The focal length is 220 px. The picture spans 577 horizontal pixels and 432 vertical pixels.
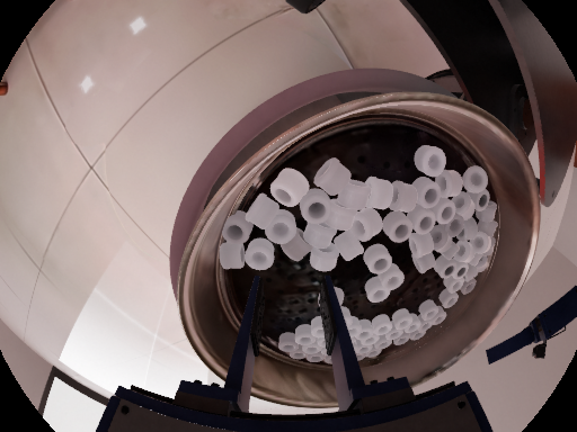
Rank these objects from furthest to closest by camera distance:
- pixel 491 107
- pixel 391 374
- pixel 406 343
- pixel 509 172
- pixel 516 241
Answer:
pixel 406 343
pixel 391 374
pixel 491 107
pixel 516 241
pixel 509 172

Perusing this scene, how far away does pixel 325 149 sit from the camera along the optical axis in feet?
0.502

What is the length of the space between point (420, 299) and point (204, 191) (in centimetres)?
26.2

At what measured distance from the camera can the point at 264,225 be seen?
15.6cm

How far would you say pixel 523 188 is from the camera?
101mm

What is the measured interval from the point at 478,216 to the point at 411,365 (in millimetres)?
210

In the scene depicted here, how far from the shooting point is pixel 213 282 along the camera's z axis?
174 millimetres

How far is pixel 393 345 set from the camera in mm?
251

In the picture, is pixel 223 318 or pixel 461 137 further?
pixel 223 318

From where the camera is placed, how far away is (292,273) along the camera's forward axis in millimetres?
200

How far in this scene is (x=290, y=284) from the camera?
205 millimetres

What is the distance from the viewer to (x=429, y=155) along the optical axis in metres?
0.136

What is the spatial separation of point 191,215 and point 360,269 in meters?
0.156

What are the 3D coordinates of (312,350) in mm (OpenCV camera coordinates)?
(30, 167, 235)

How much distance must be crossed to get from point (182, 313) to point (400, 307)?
23.5cm

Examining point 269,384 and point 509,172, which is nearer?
point 509,172

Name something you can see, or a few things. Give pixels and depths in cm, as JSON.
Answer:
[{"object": "white plastic cap", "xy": [257, 255], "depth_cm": 17.6}]

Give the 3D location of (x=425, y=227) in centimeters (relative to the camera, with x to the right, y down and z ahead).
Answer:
(11.8, 1.0, 16.4)
